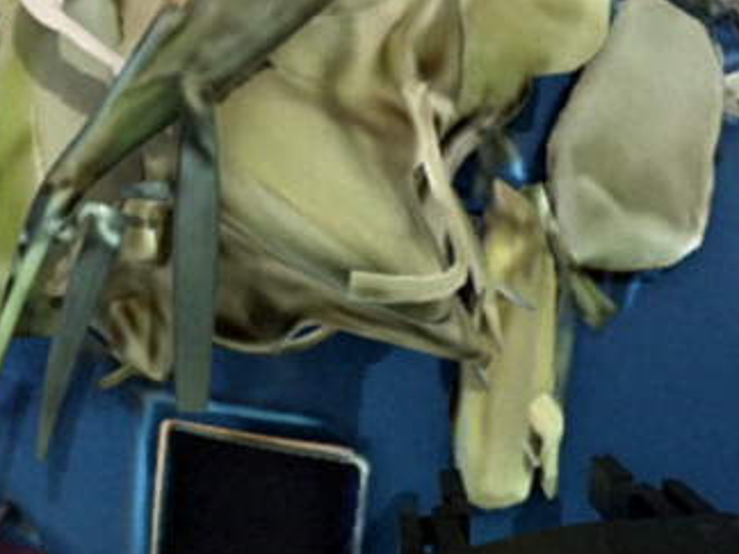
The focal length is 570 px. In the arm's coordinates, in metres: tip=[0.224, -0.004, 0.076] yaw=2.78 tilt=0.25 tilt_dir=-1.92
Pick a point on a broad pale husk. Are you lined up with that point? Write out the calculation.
Broad pale husk: pixel (616, 185)
Spot straight below the gripper: (518, 482)
Error right in the picture ≈ 0.048 m
Error up in the picture ≈ 0.112 m
Picture right, in the arm's axes = (cos(yaw), sin(yaw)) = (cos(2.78), sin(2.78)) = (-0.935, 0.354)
Picture up, in the arm's axes = (-sin(yaw), cos(yaw)) = (-0.354, -0.935)
Move = error right * picture right + error up * picture up = 0.048 * (-0.935, 0.354) + 0.112 * (-0.354, -0.935) = (-0.085, -0.088) m
Goal = tip + move = (0.224, -0.004) + (-0.085, -0.088) = (0.139, -0.092) m
Distance to move = sqrt((-0.085)^2 + (-0.088)^2) = 0.122 m
Lined up (within 0.02 m)? 0.122 >= 0.02, so no
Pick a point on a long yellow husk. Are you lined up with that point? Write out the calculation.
Long yellow husk: pixel (525, 258)
Spot straight below the gripper: (518, 482)
Error right in the picture ≈ 0.006 m
Error up in the picture ≈ 0.083 m
Picture right, in the arm's axes = (cos(yaw), sin(yaw)) = (cos(2.78), sin(2.78)) = (-0.935, 0.354)
Picture up, in the arm's axes = (-sin(yaw), cos(yaw)) = (-0.354, -0.935)
Move = error right * picture right + error up * picture up = 0.006 * (-0.935, 0.354) + 0.083 * (-0.354, -0.935) = (-0.035, -0.075) m
Goal = tip + move = (0.224, -0.004) + (-0.035, -0.075) = (0.189, -0.079) m
Distance to move = sqrt((-0.035)^2 + (-0.075)^2) = 0.083 m
Lined up (within 0.02 m)? 0.083 >= 0.02, so no
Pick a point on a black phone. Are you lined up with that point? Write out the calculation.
Black phone: pixel (242, 498)
Spot straight below the gripper: (518, 482)
Error right in the picture ≈ -0.100 m
Error up in the picture ≈ -0.005 m
Picture right, in the arm's axes = (cos(yaw), sin(yaw)) = (cos(2.78), sin(2.78)) = (-0.935, 0.354)
Picture up, in the arm's axes = (-sin(yaw), cos(yaw)) = (-0.354, -0.935)
Move = error right * picture right + error up * picture up = -0.100 * (-0.935, 0.354) + (-0.005) * (-0.354, -0.935) = (0.095, -0.031) m
Goal = tip + move = (0.224, -0.004) + (0.095, -0.031) = (0.319, -0.035) m
Distance to move = sqrt(0.095^2 + (-0.031)^2) = 0.100 m
Lined up (within 0.02 m)? 0.100 >= 0.02, so no
